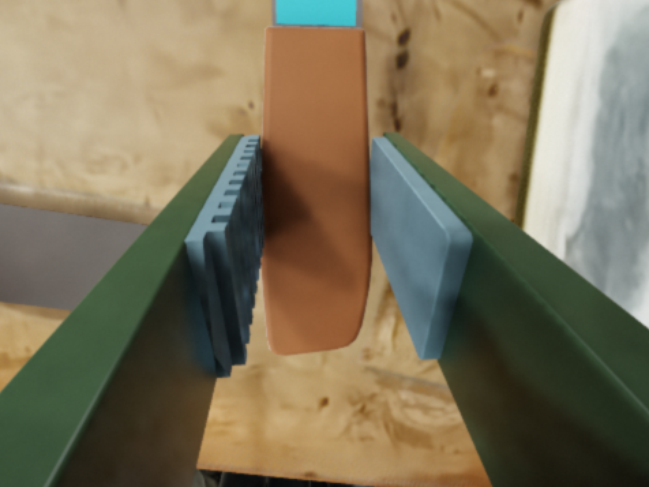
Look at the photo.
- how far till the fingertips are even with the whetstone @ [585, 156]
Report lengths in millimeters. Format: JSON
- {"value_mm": 56}
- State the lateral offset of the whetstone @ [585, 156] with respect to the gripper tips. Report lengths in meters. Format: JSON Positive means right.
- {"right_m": 0.123}
